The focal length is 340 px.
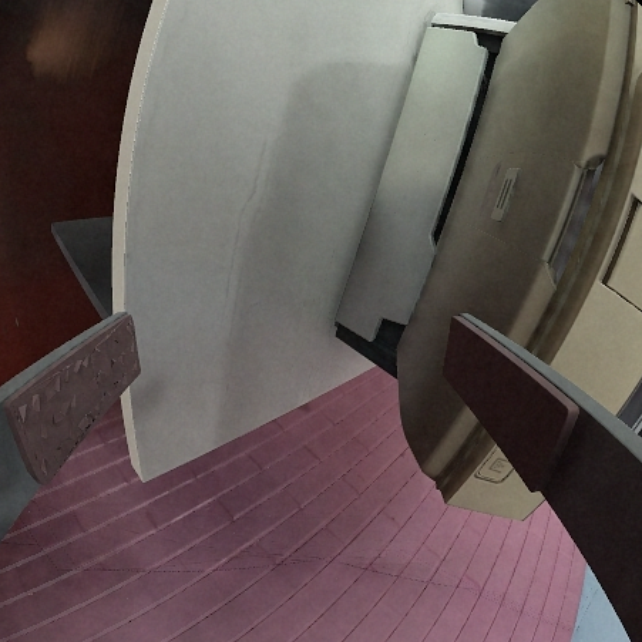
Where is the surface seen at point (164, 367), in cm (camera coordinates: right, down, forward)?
(-11.0, 3.1, 21.9)

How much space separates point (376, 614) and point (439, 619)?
0.160 metres

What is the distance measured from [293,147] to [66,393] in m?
0.210

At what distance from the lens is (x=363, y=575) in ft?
1.960

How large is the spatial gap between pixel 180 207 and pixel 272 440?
0.831 metres

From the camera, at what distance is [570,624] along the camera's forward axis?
1.588ft

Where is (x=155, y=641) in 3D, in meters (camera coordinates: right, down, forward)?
(-0.290, 0.561, 0.354)

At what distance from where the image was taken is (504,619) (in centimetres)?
51.5

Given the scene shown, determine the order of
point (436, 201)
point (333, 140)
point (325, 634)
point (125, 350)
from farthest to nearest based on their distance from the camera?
point (325, 634) → point (436, 201) → point (333, 140) → point (125, 350)

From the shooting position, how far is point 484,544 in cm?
72.6

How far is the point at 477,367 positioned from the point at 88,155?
92.3 cm

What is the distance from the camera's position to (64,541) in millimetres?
449

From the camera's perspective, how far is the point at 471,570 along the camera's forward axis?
0.647 metres

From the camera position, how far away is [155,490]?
0.649 metres

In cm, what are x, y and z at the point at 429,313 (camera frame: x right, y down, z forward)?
(8.2, -0.6, 24.8)

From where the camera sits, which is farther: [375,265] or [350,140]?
[375,265]

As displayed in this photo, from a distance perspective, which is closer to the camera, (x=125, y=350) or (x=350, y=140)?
(x=125, y=350)

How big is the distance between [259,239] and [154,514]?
2.226 ft

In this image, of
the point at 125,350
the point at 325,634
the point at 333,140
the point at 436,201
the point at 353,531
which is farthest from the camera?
the point at 353,531

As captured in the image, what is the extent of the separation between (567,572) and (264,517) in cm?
96.8

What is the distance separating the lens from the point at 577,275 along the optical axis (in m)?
0.119

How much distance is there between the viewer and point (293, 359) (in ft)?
1.137

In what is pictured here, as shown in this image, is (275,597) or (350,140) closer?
(350,140)
